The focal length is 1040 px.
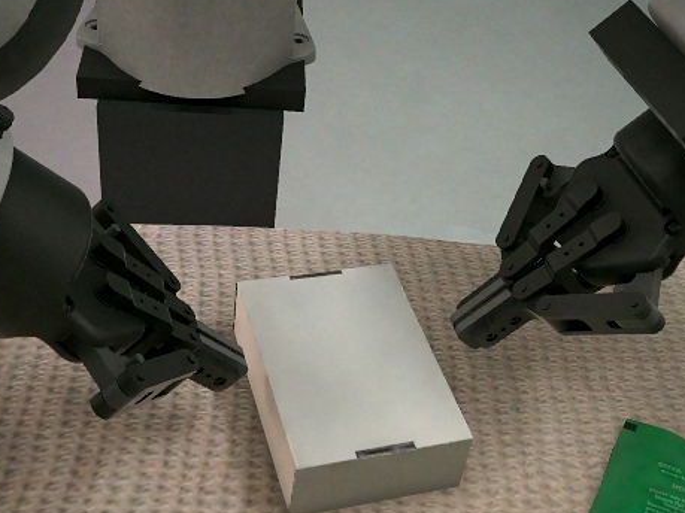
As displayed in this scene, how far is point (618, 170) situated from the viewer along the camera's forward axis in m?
0.55

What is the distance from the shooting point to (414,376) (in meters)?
0.55

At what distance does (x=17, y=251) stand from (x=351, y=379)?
20.0cm

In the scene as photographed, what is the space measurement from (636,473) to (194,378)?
0.24 m

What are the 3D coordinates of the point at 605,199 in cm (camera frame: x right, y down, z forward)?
(13.7, -3.0, 54.8)

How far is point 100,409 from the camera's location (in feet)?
1.43

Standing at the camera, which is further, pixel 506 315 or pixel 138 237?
pixel 506 315

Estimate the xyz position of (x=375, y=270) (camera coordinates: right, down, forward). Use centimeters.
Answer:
(1.9, 0.8, 60.4)

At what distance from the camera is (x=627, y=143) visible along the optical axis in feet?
1.72

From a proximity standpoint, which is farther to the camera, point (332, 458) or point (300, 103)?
point (300, 103)

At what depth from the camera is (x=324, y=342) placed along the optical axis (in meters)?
0.56

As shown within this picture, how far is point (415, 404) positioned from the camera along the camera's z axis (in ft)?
1.75

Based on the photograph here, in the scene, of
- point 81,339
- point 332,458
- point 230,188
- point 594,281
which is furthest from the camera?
point 230,188

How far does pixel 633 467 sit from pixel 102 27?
49.1cm

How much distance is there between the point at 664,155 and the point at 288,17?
361 millimetres

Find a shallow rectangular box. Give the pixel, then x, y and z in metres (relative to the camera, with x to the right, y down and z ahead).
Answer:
(324, 343), at (-0.010, 0.047, 0.557)

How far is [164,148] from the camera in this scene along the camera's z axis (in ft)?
2.62

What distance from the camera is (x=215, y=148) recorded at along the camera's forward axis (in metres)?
0.80
